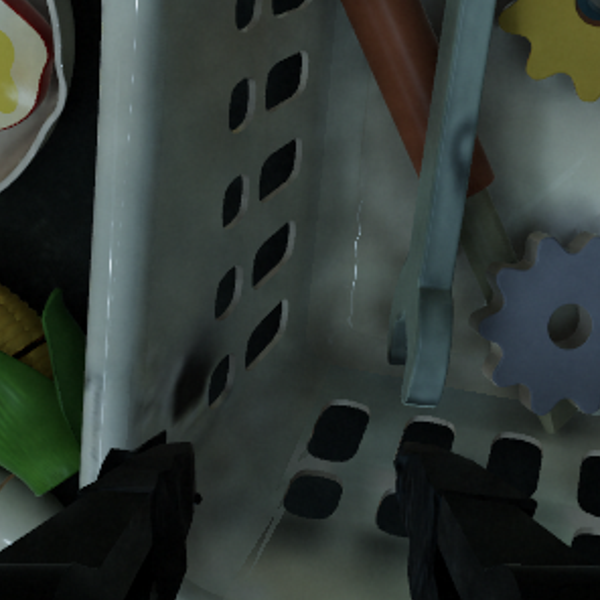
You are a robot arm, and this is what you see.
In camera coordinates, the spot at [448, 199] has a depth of 32.4 centimeters.
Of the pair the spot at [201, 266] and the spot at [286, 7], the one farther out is the spot at [286, 7].
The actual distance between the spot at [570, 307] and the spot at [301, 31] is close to 11.5 centimeters.
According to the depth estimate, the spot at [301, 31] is 33.3 centimeters from the camera.
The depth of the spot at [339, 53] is 35.6 centimeters.
